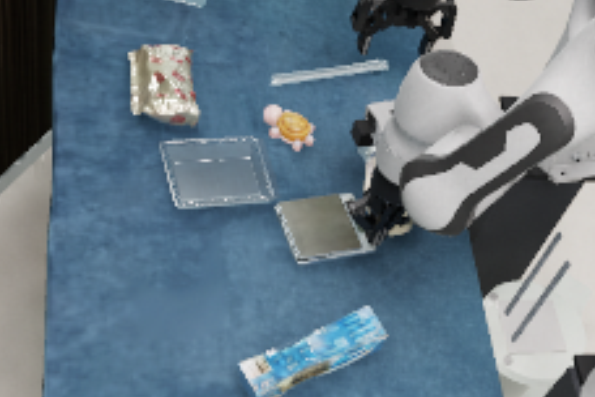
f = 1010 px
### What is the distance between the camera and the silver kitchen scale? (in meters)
Depth: 1.42m.

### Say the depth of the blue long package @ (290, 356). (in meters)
About 1.29m from the camera.

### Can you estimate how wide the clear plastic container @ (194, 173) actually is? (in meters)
Best guess: 0.15m.

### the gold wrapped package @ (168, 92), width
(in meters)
It's about 0.09m across.

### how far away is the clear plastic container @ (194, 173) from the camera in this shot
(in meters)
Approximately 1.41m.

